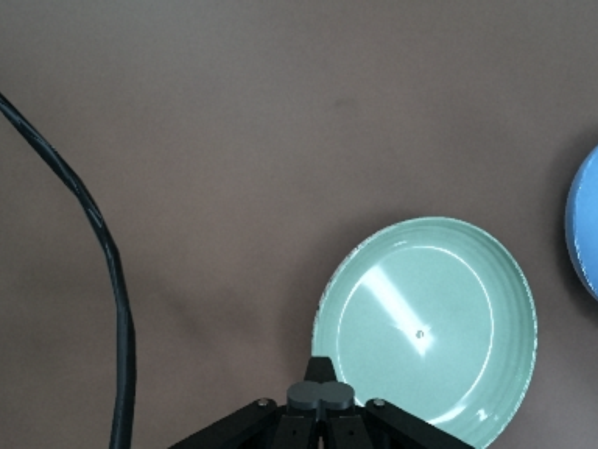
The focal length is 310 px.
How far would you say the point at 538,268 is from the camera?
294 millimetres

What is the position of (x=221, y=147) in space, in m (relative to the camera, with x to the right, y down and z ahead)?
(-0.061, -0.062, 0.255)

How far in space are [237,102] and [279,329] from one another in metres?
0.19

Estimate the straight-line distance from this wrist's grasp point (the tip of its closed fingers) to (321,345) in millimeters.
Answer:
53

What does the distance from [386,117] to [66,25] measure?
25.9cm

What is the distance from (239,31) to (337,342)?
264 millimetres

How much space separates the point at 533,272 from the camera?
0.29m

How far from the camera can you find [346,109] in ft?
0.89

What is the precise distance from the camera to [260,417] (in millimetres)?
129

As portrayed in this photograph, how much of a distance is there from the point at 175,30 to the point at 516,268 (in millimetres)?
342

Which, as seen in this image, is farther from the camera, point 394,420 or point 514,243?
point 514,243

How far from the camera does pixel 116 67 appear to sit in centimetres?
24.6

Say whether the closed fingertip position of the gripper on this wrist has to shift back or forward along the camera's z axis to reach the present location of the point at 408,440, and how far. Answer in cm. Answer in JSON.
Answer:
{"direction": "back", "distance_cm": 7.1}

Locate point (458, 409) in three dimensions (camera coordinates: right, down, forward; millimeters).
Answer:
(141, 162, 265)

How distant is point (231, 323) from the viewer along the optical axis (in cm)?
25.4

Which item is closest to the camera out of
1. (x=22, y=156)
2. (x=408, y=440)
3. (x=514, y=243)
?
(x=408, y=440)

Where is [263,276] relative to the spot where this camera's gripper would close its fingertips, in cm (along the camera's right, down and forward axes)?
(-4.1, -4.7, 7.3)

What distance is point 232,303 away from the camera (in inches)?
10.01

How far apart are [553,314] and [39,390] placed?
44.5 cm

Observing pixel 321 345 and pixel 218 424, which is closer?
pixel 218 424

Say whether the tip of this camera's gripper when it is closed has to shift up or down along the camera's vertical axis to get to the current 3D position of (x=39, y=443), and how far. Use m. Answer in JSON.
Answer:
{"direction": "down", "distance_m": 0.067}

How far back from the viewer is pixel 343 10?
0.27 meters

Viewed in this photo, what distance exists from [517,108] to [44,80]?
0.41m

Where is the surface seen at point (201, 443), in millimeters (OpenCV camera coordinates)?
(-35, 79, 115)

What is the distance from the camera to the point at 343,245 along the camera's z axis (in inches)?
10.54

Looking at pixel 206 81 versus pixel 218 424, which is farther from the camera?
pixel 206 81

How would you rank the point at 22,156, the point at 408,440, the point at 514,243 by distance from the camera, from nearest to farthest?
the point at 408,440
the point at 22,156
the point at 514,243
